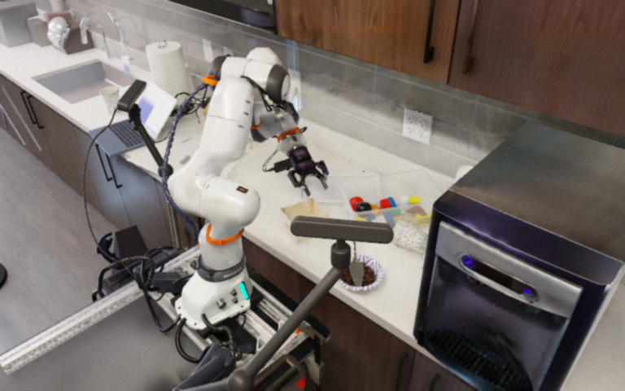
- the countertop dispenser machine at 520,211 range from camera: 101.7 cm
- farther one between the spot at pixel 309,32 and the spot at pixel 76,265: The spot at pixel 76,265
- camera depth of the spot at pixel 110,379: 121.9 cm
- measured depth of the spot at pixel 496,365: 117.5 cm
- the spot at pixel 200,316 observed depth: 127.5 cm
